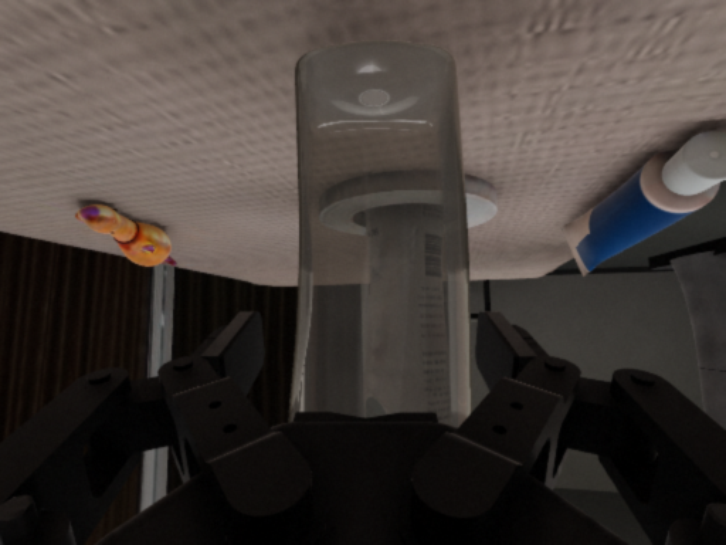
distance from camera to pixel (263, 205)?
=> approximately 30.5 cm
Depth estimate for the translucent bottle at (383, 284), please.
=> approximately 11.2 cm
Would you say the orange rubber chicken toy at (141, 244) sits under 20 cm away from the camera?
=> no
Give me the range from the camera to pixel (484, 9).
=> approximately 11.6 cm
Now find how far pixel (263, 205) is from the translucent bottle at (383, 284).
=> approximately 21.7 cm
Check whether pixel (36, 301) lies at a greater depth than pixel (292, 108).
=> yes
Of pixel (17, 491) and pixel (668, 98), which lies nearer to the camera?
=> pixel (17, 491)
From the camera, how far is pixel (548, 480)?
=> approximately 8.4 cm
